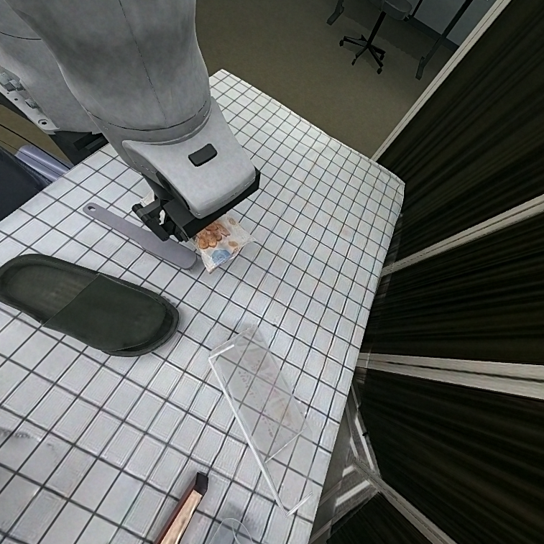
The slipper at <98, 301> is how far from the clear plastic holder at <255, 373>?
The 3D distance between the clear plastic holder at <255, 373> and the slipper at <98, 301> comes to 25.3 cm.
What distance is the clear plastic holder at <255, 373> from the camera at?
The clear plastic holder at <255, 373> sits 27.1 cm from the camera.
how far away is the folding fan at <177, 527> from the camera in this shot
The estimated depth of the folding fan at <177, 527> from the camera is 25.4 cm.
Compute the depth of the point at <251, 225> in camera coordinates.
The point at <251, 225> appears at a camera distance of 46.1 cm.
